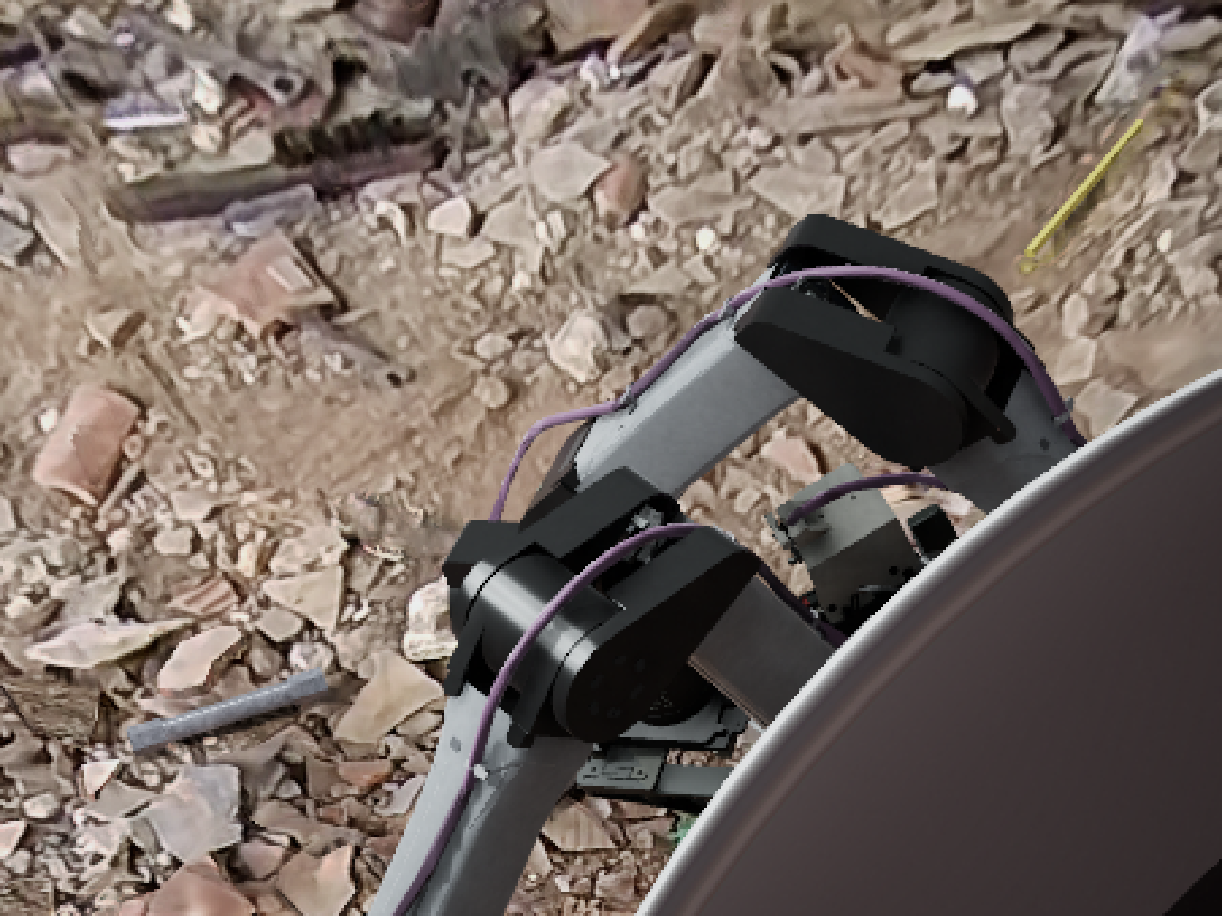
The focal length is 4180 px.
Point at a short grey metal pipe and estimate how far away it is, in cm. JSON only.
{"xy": [283, 695], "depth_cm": 262.2}
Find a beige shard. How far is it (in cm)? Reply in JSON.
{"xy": [318, 882], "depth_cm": 247.8}
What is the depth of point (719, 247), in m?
2.880
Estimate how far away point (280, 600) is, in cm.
271.1
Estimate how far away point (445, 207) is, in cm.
298.1
